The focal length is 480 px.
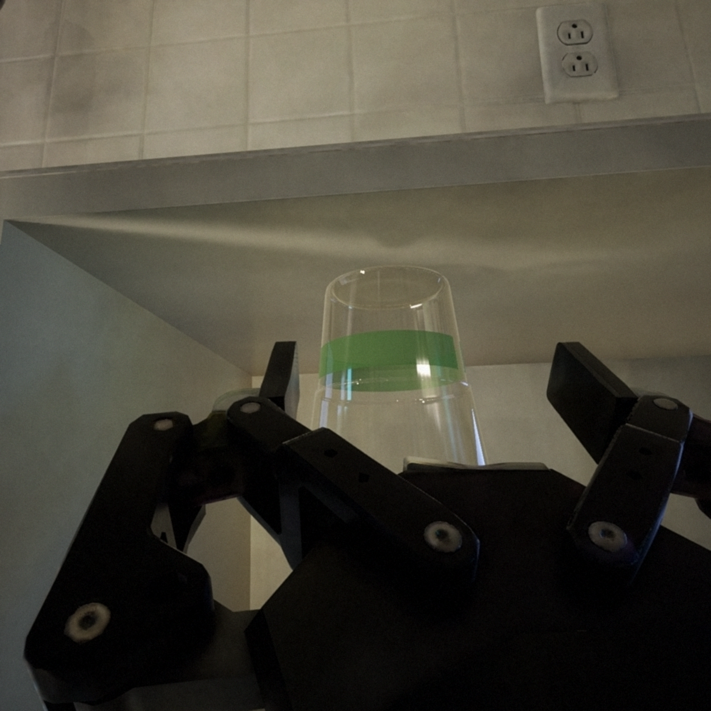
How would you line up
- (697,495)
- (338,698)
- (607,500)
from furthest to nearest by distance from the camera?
(697,495), (607,500), (338,698)

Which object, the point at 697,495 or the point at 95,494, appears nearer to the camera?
the point at 95,494

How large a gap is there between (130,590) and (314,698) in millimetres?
31

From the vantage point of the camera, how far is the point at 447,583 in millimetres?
70

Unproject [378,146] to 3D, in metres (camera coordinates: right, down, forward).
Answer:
(0.007, -0.065, 0.150)

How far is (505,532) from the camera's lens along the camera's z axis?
0.08 m

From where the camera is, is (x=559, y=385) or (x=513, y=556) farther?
(x=559, y=385)

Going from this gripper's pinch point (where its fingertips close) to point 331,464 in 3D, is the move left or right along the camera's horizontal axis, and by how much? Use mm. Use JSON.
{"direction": "left", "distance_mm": 27}

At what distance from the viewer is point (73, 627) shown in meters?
0.07

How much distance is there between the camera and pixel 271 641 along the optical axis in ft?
0.22

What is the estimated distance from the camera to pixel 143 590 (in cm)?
7.0

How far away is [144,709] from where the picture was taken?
69mm

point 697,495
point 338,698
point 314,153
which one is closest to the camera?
point 338,698

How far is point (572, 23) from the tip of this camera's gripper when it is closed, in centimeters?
49.9

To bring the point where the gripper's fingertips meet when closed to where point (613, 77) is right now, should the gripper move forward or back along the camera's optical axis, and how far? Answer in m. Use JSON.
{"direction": "forward", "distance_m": 0.300}

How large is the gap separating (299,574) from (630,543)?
5.1 cm

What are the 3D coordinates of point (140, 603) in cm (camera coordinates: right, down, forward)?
(-3.0, 3.5, 6.8)

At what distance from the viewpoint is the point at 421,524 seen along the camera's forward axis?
0.250ft

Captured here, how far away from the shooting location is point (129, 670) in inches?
2.57

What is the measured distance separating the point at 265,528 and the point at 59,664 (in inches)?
2.15

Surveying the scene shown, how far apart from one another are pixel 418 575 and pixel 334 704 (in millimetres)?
20

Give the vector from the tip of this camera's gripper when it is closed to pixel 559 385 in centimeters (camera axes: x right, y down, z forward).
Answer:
(4.2, 1.1, -1.7)

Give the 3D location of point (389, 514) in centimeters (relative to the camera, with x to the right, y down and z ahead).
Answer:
(0.5, 2.6, 7.8)

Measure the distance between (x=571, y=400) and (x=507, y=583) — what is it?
8.7cm

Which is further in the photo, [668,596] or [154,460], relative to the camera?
[154,460]

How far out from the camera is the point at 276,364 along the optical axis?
0.14m

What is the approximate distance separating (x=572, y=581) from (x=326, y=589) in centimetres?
3.8
